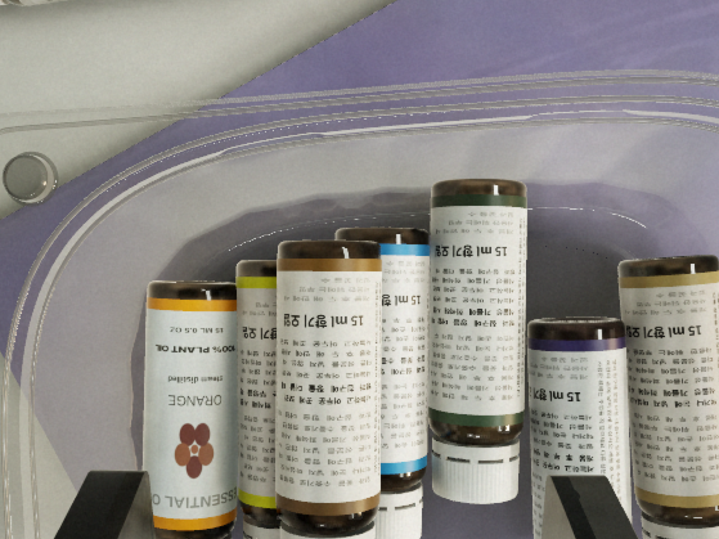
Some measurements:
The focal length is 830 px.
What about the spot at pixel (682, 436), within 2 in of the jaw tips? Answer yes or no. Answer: No.
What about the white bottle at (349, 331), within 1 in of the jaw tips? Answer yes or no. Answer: No.
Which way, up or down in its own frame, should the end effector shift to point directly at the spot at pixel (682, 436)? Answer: Down.
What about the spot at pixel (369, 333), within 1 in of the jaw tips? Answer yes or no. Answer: No.
